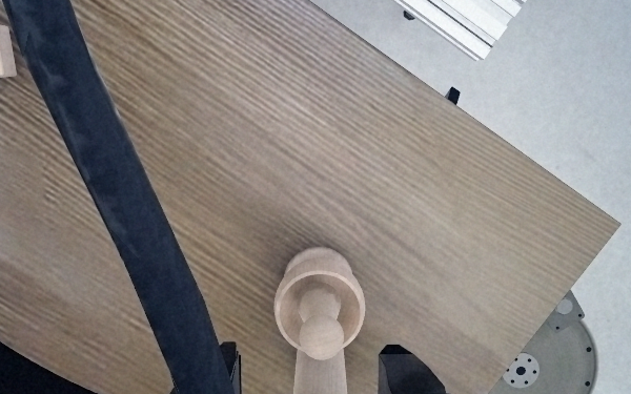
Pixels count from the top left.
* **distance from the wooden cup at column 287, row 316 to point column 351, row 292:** 3.7 cm
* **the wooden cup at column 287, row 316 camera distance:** 31.5 cm
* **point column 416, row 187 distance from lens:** 35.1 cm
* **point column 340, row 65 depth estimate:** 33.9 cm
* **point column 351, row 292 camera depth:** 31.2 cm
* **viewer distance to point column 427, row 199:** 35.3 cm
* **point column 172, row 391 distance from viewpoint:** 17.1 cm
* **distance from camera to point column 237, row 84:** 34.0 cm
